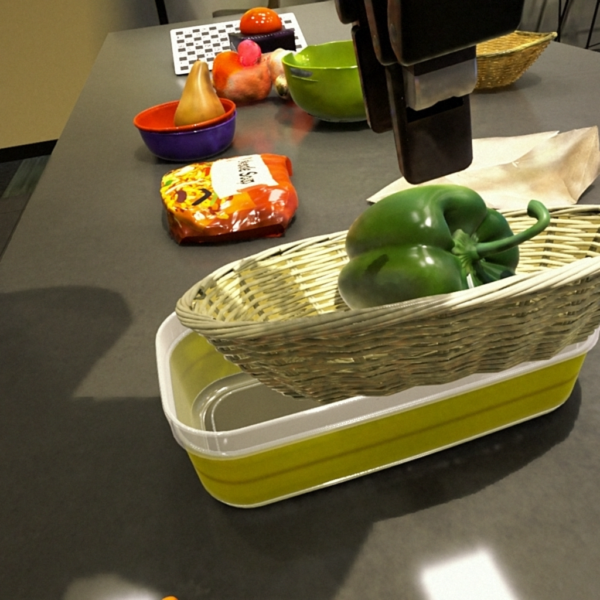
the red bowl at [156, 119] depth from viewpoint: 76.5 cm
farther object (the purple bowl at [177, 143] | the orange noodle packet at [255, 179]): the purple bowl
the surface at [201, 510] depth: 27.7 cm
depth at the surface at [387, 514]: 26.5 cm
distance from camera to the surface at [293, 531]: 26.3 cm
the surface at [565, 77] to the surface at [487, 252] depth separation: 60.8 cm
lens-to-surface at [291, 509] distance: 27.2 cm
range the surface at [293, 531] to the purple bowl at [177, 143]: 54.6 cm
